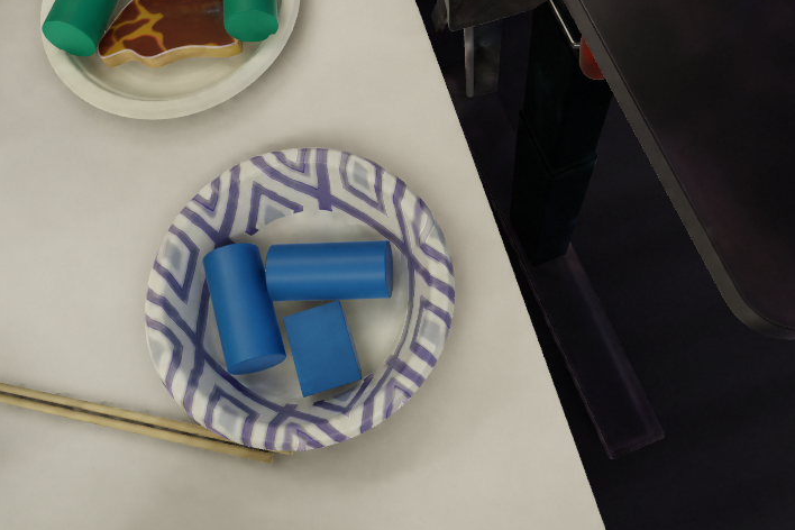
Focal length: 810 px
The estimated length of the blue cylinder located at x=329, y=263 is 0.06 m.
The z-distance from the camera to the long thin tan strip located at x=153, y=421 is 0.41 m.
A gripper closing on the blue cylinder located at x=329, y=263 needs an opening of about 0.03 m.
